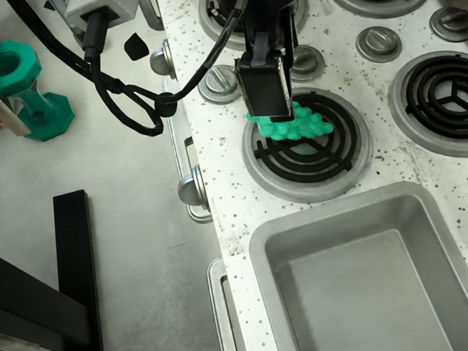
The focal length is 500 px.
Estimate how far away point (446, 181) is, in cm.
49.8
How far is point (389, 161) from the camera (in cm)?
51.1
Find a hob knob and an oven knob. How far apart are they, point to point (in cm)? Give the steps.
Hob knob: at (377, 40), depth ≈ 57.6 cm
Oven knob: at (159, 58), depth ≈ 63.5 cm
Difference in the image plane ≈ 26.7 cm
Depth difference = 63.5 - 57.6 = 5.9 cm
Distance = √(difference in the image plane² + depth difference²) = √(26.7² + 5.9²) = 27.3 cm
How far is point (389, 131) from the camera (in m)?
0.528
